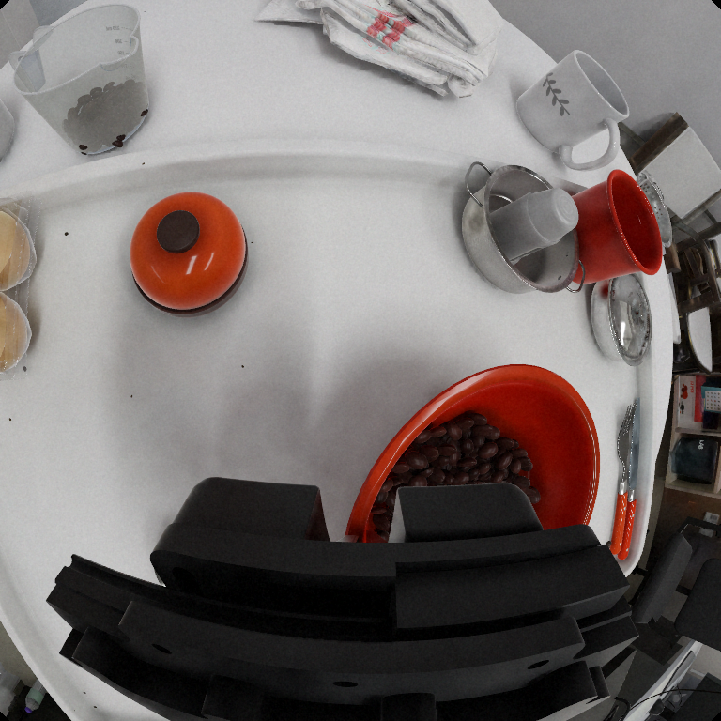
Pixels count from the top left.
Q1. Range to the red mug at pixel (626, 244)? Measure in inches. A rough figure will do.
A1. About 7 inches

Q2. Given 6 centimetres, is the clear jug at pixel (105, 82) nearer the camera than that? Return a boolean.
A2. False

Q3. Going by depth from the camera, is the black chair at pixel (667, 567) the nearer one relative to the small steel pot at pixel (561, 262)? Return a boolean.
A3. False

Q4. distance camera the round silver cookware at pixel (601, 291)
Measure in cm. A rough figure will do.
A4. About 27 centimetres

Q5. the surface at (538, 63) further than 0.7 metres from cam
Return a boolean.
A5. False

